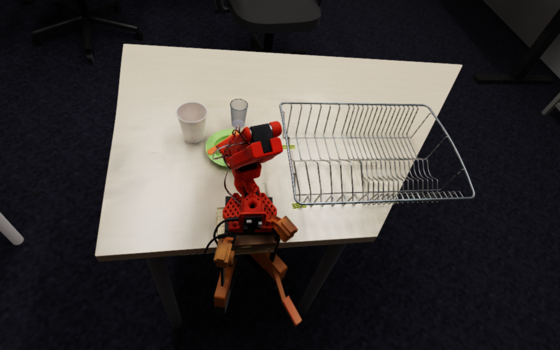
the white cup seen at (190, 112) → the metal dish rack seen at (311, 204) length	0.397 m
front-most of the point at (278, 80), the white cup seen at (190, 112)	the white cup seen at (190, 112)
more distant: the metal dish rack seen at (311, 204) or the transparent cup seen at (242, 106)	the transparent cup
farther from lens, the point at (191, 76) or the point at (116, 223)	the point at (191, 76)
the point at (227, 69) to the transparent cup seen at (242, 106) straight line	0.232 m
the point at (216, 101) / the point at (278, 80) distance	0.217 m
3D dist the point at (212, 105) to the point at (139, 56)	0.311 m
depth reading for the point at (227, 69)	1.108 m
